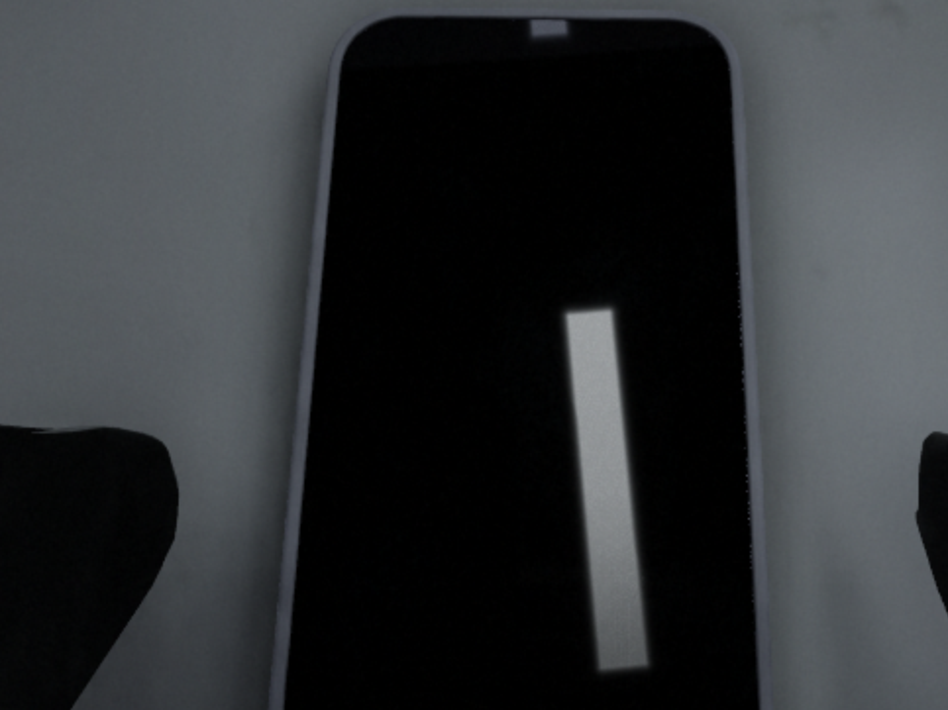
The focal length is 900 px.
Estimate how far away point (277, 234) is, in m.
0.16
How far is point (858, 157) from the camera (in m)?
0.17
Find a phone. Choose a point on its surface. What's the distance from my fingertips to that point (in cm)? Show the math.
Where the fingertips would meet: at (537, 424), depth ≈ 10.3 cm
Phone: at (525, 248), depth ≈ 15.2 cm
Ahead = object depth − fingertip depth = 15.2 − 10.3 = 4.9 cm
Right of the fingertips ≈ -0.5 cm
Down from the fingertips ≈ -2.6 cm
Distance = √(ahead² + right² + down²) = √(4.9² + (-0.5)² + (-2.6)²) = 5.6 cm
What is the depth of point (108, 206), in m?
0.16
